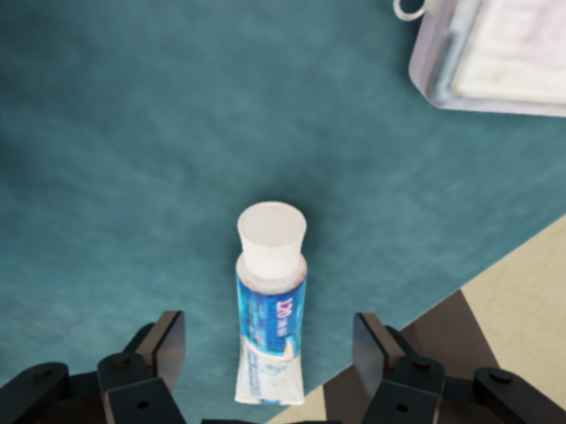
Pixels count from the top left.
[request] Find the distance between pixel (148, 326) and the camera.
[reply] About 13.7 cm.
[request] Between pixel (342, 131) and pixel (146, 82), how far is it?
[reply] About 8.3 cm.
[request] Work out how far pixel (363, 408) is from the camera's viewpoint.
[reply] About 37.8 cm.
[request] Depth to pixel (274, 184), please.
[reply] About 18.4 cm.
[request] I'd like the distance from the camera to pixel (276, 389).
[reply] About 26.1 cm.
[request] depth check: pixel (125, 359) vs pixel (146, 82), which is farther
[reply] Pixel (146, 82).
